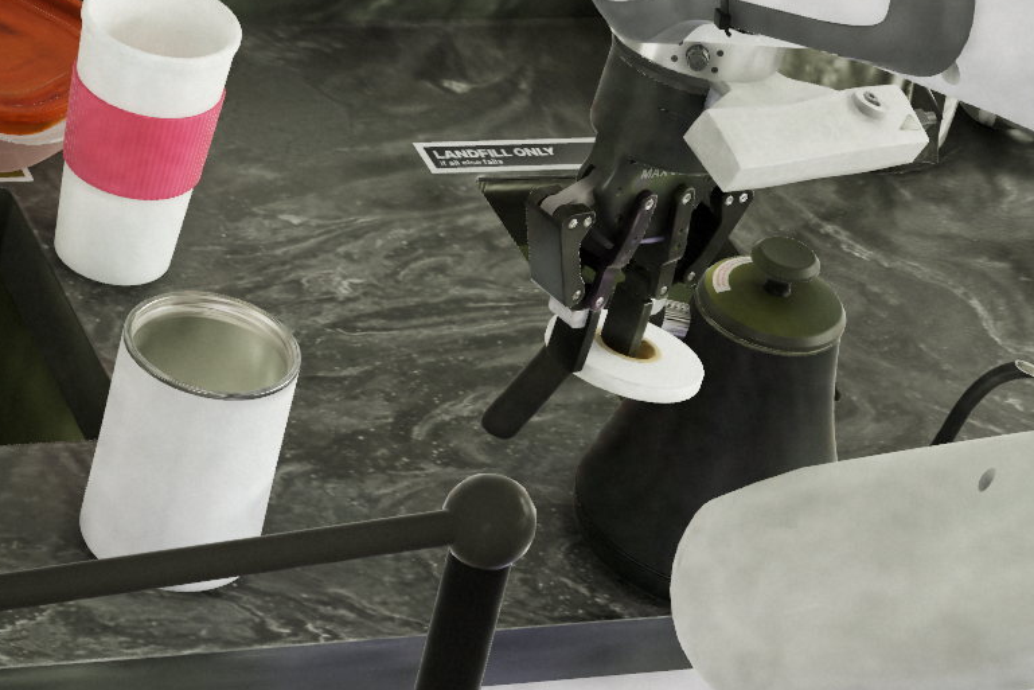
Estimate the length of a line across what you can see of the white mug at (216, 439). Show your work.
True size ~ 9.1 cm
Edge pixels: (105, 413), (278, 454)
Apparent size = sqrt((278 - 105)**2 + (454 - 413)**2) = 178 px
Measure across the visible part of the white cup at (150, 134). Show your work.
True size ~ 8.2 cm
Edge pixels: (67, 111), (208, 151)
Apparent size = sqrt((208 - 67)**2 + (151 - 111)**2) = 147 px
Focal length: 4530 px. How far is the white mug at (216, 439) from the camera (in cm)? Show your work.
Distance = focal length * true size / apparent size = 4530 * 9.1 / 178 = 231.6 cm
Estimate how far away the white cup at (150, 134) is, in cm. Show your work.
Distance = focal length * true size / apparent size = 4530 * 8.2 / 147 = 252.7 cm
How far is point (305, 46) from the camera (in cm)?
285.9
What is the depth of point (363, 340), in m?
2.595
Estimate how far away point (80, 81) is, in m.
2.527
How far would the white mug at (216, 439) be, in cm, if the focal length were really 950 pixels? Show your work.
Distance = focal length * true size / apparent size = 950 * 9.1 / 178 = 48.6 cm
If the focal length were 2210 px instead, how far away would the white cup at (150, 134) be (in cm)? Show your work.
Distance = focal length * true size / apparent size = 2210 * 8.2 / 147 = 123.3 cm
